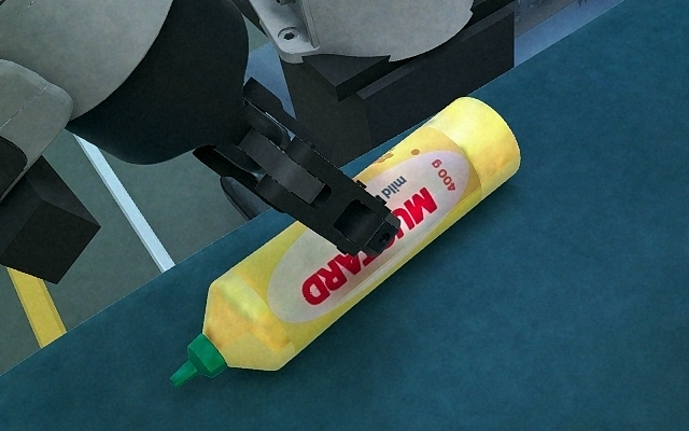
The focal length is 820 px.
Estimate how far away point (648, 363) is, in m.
0.42
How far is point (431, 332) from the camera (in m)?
0.45
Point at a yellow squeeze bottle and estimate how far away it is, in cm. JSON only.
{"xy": [320, 290], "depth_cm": 42.6}
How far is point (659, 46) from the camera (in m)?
0.57
